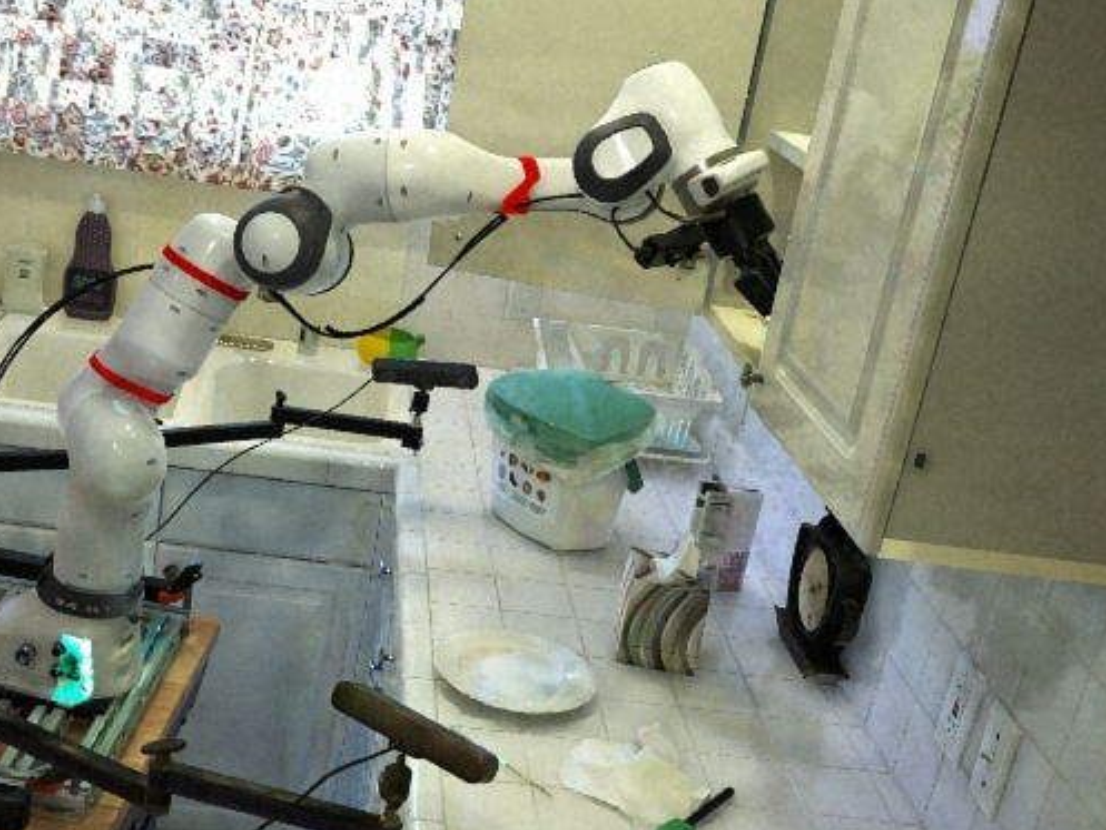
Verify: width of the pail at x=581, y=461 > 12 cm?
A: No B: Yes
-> B: Yes
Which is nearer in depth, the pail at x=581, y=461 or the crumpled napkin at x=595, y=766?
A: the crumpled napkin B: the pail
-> A: the crumpled napkin
